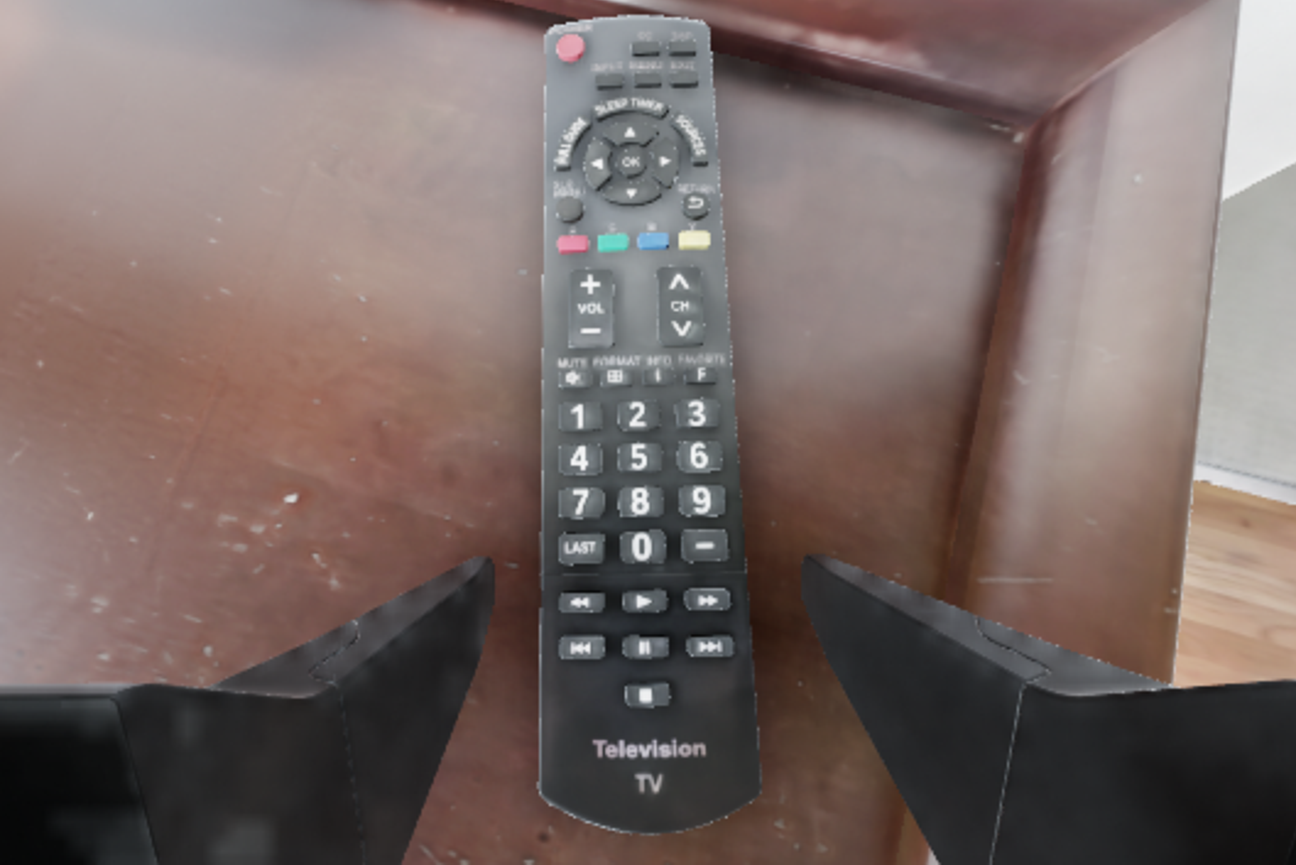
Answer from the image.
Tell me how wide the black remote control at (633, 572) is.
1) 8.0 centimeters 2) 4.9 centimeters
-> 2
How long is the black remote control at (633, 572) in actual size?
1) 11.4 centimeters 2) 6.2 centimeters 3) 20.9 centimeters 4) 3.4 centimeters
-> 3
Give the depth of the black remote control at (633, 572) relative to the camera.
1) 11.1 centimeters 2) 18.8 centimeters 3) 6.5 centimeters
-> 1
